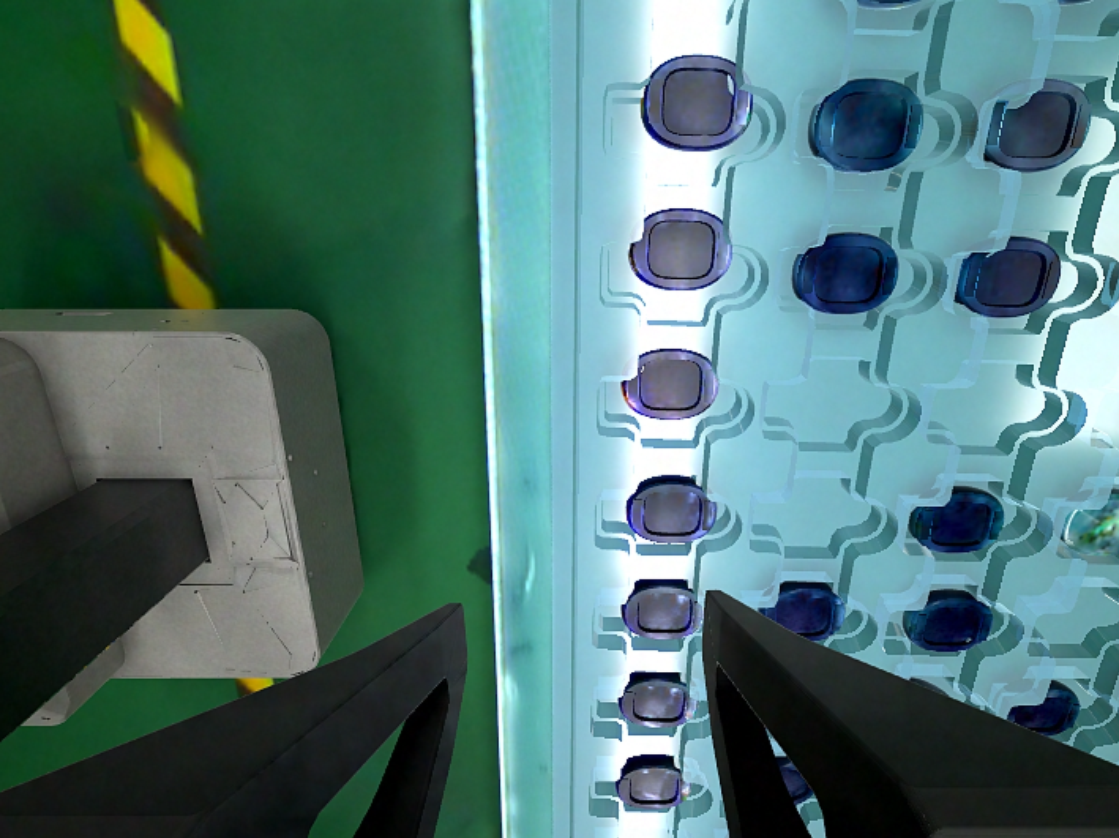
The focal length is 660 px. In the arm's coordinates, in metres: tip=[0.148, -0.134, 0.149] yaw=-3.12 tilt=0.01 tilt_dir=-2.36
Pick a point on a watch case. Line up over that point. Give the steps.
Watch case: at (684, 515)
Going straight down, the gripper lands at: (591, 453)
Gap right in the picture: about 0.032 m
Gap up in the picture: about -0.026 m
Picture right, in the arm's axes = (cos(yaw), sin(yaw)) = (cos(-3.12), sin(-3.12)) = (-1.000, -0.022)
Picture up, in the arm's axes = (-sin(yaw), cos(yaw)) = (0.022, -1.000)
Move = gap right * picture right + gap up * picture up = 0.032 * (-1.000, -0.022) + (-0.026) * (0.022, -1.000) = (-0.033, 0.025) m
New position = tip + move = (0.148, -0.134) + (-0.033, 0.025) = (0.115, -0.109) m
Length of the move = sqrt((-0.033)^2 + 0.025^2) = 0.041 m
Lined up already (within 0.02 m)? 0.041 >= 0.02, so no
